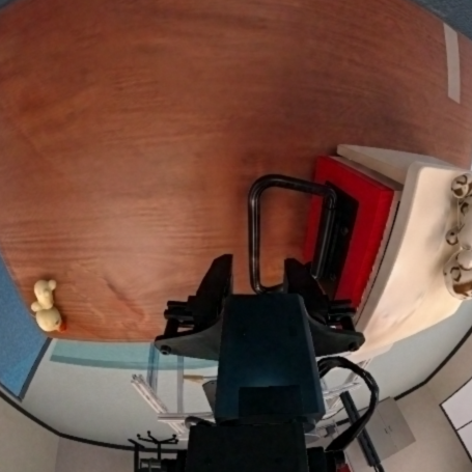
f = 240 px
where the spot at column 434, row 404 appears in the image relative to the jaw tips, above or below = below
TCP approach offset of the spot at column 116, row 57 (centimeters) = 4
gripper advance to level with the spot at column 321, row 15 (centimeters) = 7
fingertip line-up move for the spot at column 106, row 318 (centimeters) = 17 left, then 11 down
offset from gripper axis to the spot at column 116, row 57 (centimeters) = 10 left, then 14 up
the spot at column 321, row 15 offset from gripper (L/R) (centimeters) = 5 right
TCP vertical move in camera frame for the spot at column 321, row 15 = up
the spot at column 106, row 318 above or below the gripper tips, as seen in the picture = below
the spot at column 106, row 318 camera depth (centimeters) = 23
